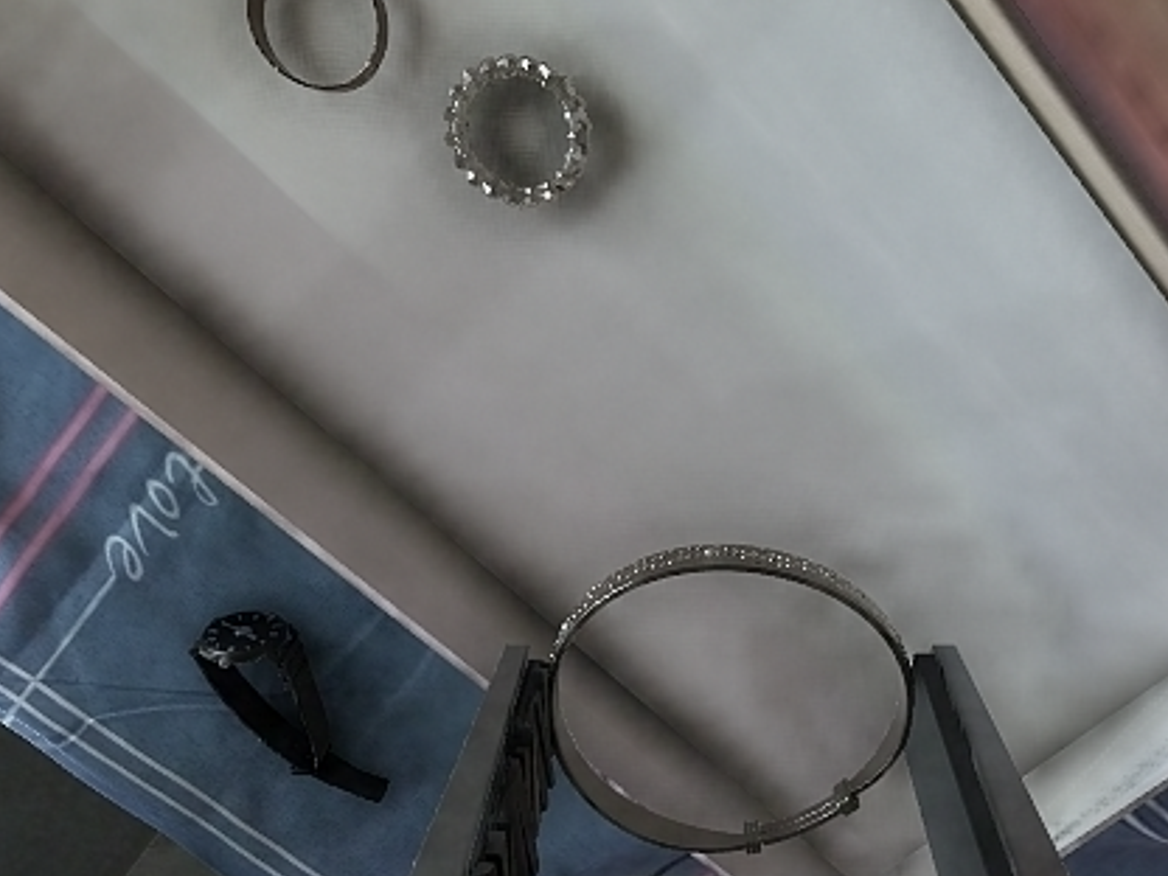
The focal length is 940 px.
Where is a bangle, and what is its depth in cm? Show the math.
Position in the image: (883, 762)
Edges: (548, 699), (914, 699)
Apparent span = 914 - 548 = 366 px
Physical span: about 6.0 cm
Distance from the camera = focal length * physical span / apparent span = 940 * 6.0 / 366 = 15.4 cm
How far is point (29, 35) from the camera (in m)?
0.145
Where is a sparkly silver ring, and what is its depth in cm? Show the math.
Position in the image: (473, 85)
Edges: (449, 130), (592, 130)
Apparent span = 592 - 449 = 143 px
Physical span: about 2.2 cm
Distance from the camera = focal length * physical span / apparent span = 940 * 2.2 / 143 = 14.5 cm
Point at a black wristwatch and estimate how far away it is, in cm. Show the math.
Position in the image: (242, 700)
Edges: (226, 614), (333, 785)
Apparent span = sqrt((333 - 226)^2 + (785 - 614)^2) = 202 px
Physical span: about 9.2 cm
Distance from the camera = focal length * physical span / apparent span = 940 * 9.2 / 202 = 42.8 cm
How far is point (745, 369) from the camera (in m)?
0.169
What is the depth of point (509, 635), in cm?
18.0
